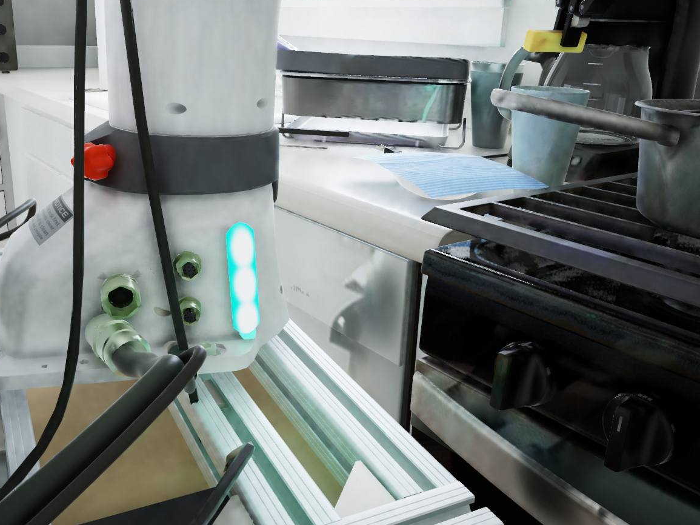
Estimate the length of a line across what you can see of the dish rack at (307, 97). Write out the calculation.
Actual size ~ 30.0 cm
Opposite edges: (282, 98), (464, 101)
Size in pixels = sqrt((464 - 282)**2 + (101 - 98)**2) = 182 px
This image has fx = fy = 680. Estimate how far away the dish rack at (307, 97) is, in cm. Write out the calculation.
Depth = focal length * actual size / size in pixels = 680 * 30.0 / 182 = 112.1 cm
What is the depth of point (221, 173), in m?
0.421
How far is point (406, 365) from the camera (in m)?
0.785
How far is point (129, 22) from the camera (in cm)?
35.7
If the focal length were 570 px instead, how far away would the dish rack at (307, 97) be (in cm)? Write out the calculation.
Depth = focal length * actual size / size in pixels = 570 * 30.0 / 182 = 94.0 cm
